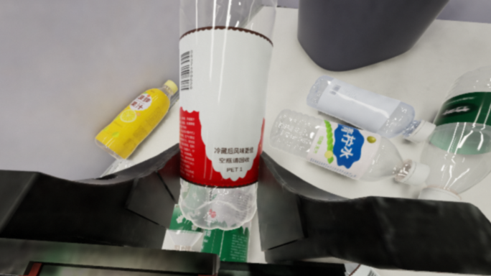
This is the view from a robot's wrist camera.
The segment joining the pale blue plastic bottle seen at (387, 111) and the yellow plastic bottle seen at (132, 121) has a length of 43.2 cm.
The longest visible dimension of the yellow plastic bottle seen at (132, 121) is 19.9 cm.
